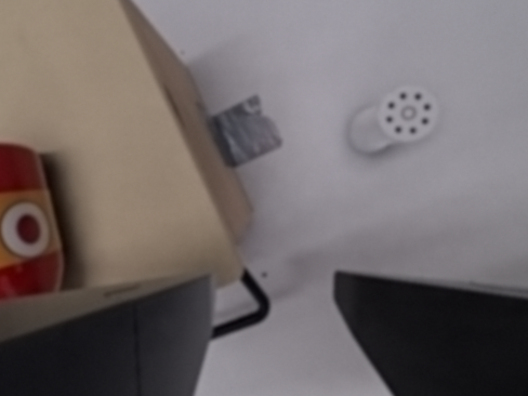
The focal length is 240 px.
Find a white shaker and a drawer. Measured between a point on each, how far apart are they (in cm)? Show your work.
White shaker: at (374, 124), depth ≈ 13.6 cm
Drawer: at (233, 327), depth ≈ 15.6 cm
Gap across the image ≈ 14.7 cm
Depth gap = 15.6 - 13.6 = 2.0 cm
Distance = √(gap across the image² + depth gap²) = √(14.7² + 2.0²) = 14.8 cm
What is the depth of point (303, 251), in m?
0.20
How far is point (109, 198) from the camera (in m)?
0.10
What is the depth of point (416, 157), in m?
0.18
